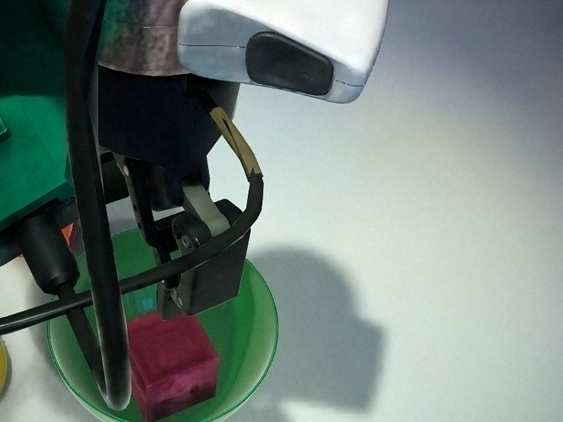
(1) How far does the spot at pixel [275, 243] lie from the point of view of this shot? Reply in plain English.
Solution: It's 70.7 cm away.
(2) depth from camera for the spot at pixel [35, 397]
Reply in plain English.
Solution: Close to 59.5 cm.
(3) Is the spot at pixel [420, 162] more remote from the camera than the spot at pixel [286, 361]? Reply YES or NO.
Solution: YES
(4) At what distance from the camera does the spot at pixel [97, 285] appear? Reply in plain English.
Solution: The depth is 14.9 cm.
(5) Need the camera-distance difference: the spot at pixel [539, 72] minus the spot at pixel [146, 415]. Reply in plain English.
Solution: By about 31.6 cm.
